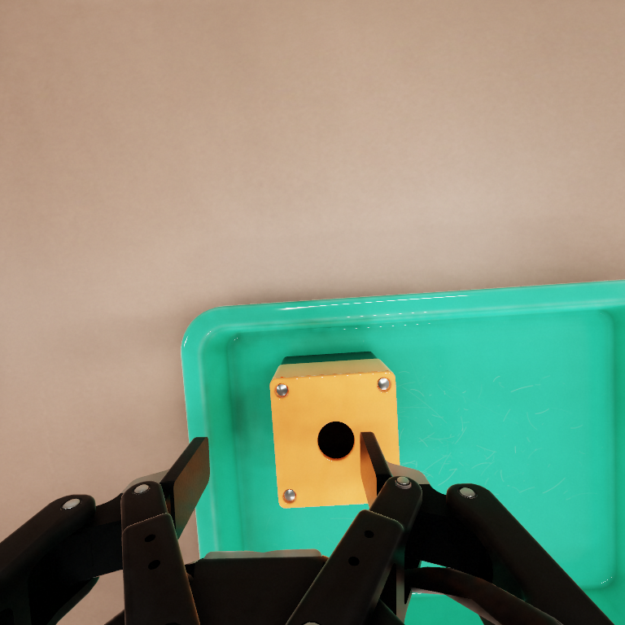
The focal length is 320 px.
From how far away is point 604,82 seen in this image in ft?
0.759

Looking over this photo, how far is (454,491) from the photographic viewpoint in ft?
0.324

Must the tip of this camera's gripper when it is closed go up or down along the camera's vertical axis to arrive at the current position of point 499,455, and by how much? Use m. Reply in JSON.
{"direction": "down", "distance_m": 0.044}

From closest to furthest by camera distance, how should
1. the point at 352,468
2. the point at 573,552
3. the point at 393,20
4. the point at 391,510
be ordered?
the point at 391,510 → the point at 352,468 → the point at 393,20 → the point at 573,552

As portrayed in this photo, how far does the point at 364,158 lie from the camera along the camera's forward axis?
23.7cm

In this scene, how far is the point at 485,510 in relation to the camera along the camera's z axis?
90mm

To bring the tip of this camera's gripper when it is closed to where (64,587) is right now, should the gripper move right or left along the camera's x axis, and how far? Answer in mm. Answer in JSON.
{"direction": "left", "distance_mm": 60}

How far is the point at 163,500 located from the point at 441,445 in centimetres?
21.3

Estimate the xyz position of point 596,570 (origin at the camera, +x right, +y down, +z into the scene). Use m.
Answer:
(0.224, 0.203, 0.252)

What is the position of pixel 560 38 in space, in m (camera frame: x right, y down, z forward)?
(0.179, -0.197, 0.230)

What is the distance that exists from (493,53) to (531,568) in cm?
30.4

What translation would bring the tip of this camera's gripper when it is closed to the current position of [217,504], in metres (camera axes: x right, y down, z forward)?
(-0.052, 0.066, 0.062)

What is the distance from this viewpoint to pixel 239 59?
23.4cm

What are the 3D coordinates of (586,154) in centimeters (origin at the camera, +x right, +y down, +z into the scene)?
(20.2, -11.7, 23.5)

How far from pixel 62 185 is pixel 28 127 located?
0.160ft

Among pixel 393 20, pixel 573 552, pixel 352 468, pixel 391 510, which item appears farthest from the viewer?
pixel 573 552

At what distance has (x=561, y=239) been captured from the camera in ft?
0.784

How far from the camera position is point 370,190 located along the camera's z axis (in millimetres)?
238

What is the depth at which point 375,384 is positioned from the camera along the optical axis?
0.179m

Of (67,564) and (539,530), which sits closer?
(67,564)

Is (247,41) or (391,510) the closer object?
(391,510)

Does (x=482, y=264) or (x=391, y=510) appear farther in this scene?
(x=482, y=264)

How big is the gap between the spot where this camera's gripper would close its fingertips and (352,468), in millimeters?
50

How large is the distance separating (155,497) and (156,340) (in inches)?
6.63

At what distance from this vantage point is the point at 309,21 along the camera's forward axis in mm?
231

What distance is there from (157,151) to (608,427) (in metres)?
0.402

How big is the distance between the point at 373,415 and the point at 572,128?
25.4cm
